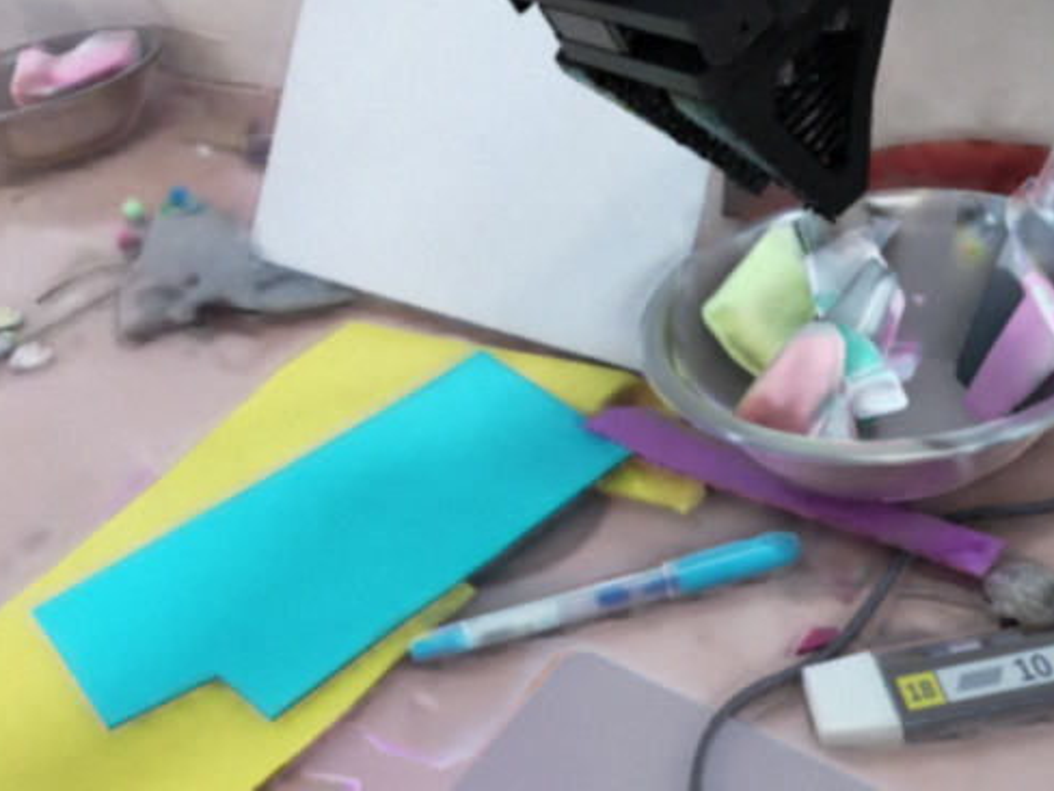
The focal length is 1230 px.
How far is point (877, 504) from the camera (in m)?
0.404
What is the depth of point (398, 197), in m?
0.567
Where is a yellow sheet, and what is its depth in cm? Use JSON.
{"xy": [1, 686], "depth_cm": 40.9}
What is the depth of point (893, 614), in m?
0.375
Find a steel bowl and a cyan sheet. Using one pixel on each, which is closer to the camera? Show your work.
Steel bowl: pixel (39, 128), depth ≈ 79.0 cm
Cyan sheet: pixel (230, 604), depth ≈ 42.0 cm
Depths: 42.0 < 79.0
Closer to the camera: cyan sheet
